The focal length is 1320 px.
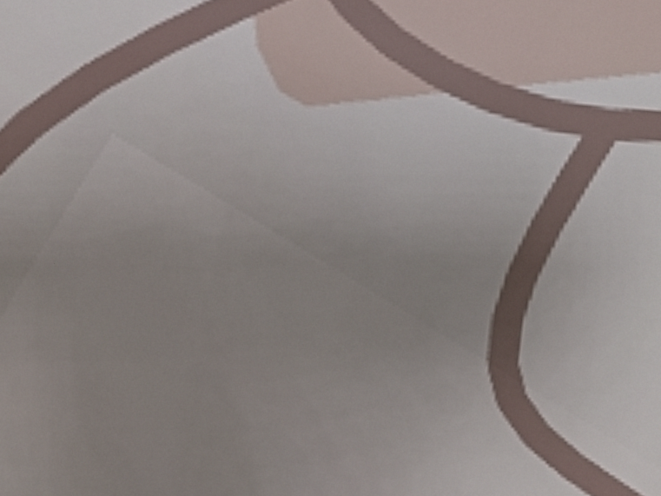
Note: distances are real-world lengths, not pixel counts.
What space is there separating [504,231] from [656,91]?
0.063 metres

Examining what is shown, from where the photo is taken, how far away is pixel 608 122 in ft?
1.310

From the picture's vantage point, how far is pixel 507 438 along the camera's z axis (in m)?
0.423

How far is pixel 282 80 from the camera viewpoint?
39.6 centimetres

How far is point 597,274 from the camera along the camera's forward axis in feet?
1.346

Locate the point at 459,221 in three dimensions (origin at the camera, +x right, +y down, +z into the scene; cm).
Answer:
(4.0, -0.8, 40.7)

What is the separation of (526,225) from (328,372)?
0.077m

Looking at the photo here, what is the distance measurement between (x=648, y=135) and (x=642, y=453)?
10.3 centimetres

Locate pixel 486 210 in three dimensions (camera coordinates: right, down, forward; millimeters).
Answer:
(48, -11, 406)

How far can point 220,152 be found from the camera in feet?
1.316

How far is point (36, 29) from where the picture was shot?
39.1 cm

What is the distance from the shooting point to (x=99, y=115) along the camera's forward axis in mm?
398

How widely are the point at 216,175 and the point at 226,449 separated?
8.8 centimetres

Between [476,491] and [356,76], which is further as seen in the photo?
[476,491]

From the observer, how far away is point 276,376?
0.418 m

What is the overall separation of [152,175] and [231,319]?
5.1cm

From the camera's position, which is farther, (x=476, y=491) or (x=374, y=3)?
(x=476, y=491)

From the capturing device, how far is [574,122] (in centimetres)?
39.9

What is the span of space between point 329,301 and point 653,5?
13.4 cm

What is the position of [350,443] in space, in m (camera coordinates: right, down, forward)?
(0.006, 0.062, 0.423)
